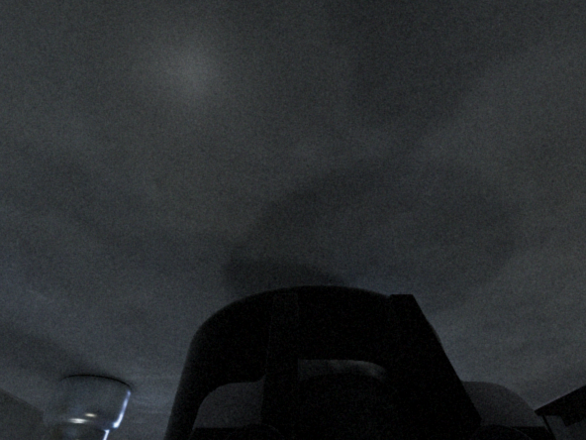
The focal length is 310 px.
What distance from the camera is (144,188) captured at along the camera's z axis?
0.172 m

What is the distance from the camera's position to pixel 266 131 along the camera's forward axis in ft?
0.484

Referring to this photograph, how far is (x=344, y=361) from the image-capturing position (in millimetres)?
128

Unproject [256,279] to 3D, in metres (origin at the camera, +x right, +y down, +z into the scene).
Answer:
(-0.027, 0.044, 0.234)

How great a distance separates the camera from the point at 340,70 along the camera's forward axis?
0.128 metres

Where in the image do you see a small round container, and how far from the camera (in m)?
(79, 399), 0.347 m

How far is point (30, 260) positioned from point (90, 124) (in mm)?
132

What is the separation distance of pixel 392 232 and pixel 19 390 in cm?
50.4

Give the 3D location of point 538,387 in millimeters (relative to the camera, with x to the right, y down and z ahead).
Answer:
(324, 221, 413)

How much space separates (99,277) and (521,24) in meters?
0.279

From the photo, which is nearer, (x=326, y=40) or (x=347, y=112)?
(x=326, y=40)

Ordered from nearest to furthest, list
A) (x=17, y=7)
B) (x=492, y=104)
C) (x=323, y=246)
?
(x=17, y=7), (x=492, y=104), (x=323, y=246)

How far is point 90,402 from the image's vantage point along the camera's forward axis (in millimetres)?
349

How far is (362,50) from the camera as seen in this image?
4.82 inches

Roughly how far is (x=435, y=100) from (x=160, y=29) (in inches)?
4.55

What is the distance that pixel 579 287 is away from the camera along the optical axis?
24.4 cm

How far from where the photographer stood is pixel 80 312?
0.267m

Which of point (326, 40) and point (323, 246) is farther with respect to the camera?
point (323, 246)

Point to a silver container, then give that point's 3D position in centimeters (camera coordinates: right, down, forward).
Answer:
[79, 436], at (-22.4, 22.7, 33.5)
